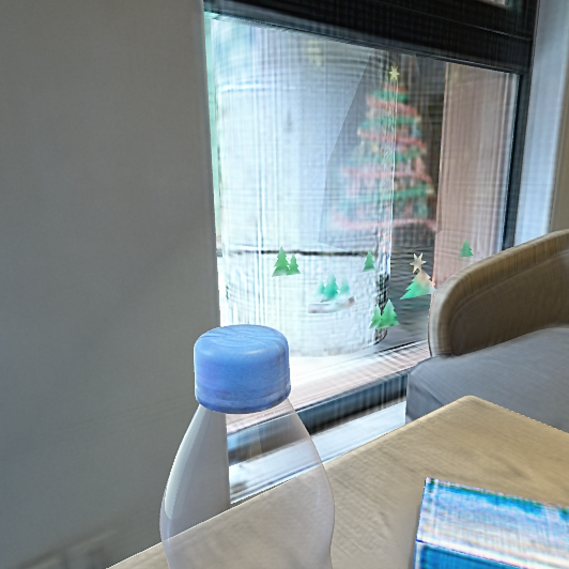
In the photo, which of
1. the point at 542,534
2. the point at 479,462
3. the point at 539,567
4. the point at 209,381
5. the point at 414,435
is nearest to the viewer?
the point at 209,381

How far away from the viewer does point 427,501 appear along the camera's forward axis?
0.346m

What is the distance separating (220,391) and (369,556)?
258 millimetres

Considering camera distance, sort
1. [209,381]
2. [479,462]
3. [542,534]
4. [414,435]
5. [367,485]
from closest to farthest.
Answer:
[209,381] → [542,534] → [367,485] → [479,462] → [414,435]

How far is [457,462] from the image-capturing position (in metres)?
0.434

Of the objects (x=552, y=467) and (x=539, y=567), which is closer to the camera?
(x=539, y=567)

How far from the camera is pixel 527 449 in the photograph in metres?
0.451

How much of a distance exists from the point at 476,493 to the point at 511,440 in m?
0.145

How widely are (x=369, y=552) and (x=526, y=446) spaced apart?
0.225m

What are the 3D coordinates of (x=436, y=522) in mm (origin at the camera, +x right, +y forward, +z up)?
(110, 324, -173)

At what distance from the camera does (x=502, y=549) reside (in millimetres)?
298

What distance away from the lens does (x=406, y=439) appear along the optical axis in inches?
18.72

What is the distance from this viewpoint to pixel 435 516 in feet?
1.082

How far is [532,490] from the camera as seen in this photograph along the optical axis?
392 mm

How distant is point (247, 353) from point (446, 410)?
1.492 feet

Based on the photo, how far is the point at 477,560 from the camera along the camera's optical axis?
293mm

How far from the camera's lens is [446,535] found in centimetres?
31.2

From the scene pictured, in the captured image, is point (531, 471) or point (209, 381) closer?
point (209, 381)

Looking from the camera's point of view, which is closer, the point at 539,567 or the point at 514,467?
the point at 539,567

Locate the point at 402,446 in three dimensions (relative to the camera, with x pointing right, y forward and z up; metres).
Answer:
(0.121, 0.462, -0.168)

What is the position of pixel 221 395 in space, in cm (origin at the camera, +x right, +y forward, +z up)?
(-2.0, 14.7, -3.6)

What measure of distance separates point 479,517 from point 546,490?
0.356 feet

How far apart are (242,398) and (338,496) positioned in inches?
11.50
